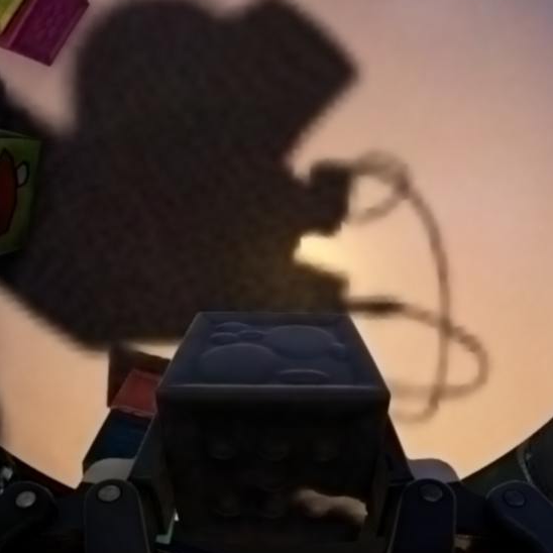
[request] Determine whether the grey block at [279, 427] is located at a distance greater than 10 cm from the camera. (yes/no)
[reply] no
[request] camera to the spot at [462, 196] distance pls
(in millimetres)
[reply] 247 mm
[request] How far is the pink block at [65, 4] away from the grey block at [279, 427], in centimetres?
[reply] 27.6 cm
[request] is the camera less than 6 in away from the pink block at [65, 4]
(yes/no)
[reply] no
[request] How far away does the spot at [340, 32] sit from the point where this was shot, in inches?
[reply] 8.6 in
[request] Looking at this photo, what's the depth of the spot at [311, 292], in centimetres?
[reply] 26.1 cm
